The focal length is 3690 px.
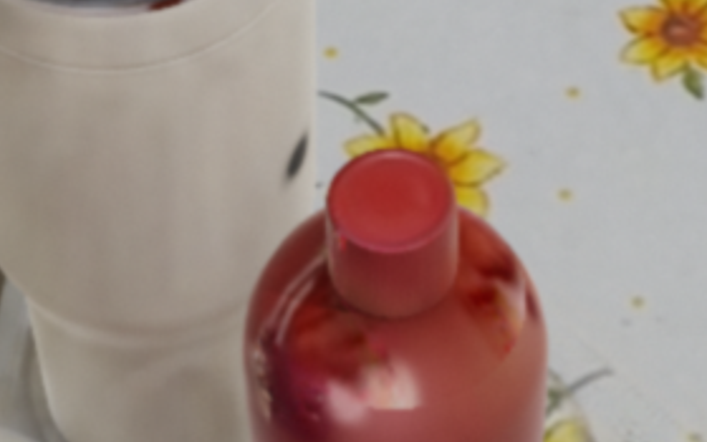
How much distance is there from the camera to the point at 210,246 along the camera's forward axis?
3.309ft

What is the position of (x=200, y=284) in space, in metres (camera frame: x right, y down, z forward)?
(-0.042, 0.017, 1.021)

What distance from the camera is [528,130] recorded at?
120.5 cm

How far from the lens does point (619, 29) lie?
4.030ft

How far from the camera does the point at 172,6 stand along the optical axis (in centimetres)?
92.0

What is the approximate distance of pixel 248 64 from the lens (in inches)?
37.51

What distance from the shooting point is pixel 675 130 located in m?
1.20

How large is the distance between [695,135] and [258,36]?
0.29 meters

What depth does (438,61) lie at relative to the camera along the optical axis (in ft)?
4.01

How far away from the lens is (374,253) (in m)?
0.89

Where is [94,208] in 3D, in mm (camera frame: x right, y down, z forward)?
(-69, -3, 986)
